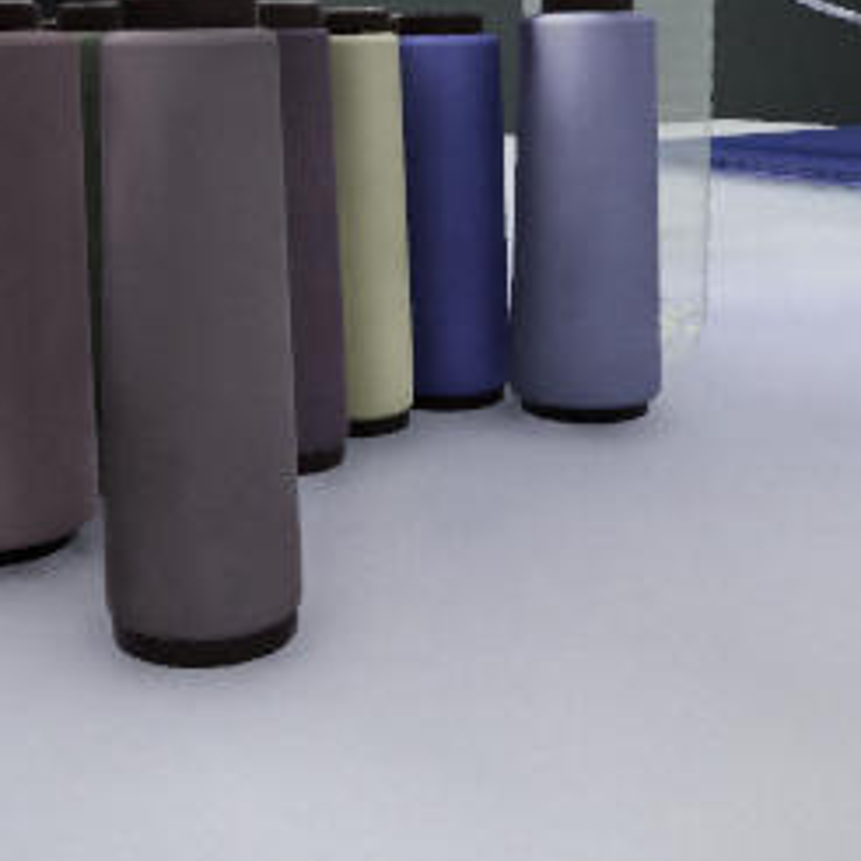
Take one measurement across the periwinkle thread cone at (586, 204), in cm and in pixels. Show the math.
True size: about 4.1 cm
Edge pixels: (515, 204), (657, 204)
Size in pixels = 657 - 515 = 142 px
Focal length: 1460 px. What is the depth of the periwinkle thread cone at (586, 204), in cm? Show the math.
Distance = focal length * true size / size in pixels = 1460 * 4.1 / 142 = 42.2 cm
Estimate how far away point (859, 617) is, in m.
0.29
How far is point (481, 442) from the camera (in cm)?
41.9
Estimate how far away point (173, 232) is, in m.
0.27
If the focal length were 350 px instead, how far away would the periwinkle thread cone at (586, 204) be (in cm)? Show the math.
Distance = focal length * true size / size in pixels = 350 * 4.1 / 142 = 10.1 cm
